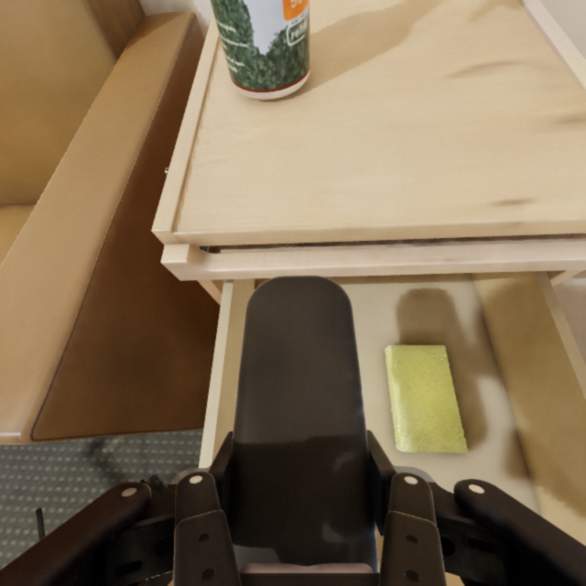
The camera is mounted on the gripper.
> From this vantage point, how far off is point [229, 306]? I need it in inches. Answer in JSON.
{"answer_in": 11.0}
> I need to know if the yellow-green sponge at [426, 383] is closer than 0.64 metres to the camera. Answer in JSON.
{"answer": true}
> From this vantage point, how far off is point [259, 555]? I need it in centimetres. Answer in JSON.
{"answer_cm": 9.0}
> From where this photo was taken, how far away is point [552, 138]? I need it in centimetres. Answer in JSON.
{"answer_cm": 22.1}
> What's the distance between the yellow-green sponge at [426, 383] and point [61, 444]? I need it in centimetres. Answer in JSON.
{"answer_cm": 108.4}
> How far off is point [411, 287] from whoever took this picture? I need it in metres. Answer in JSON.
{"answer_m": 0.373}
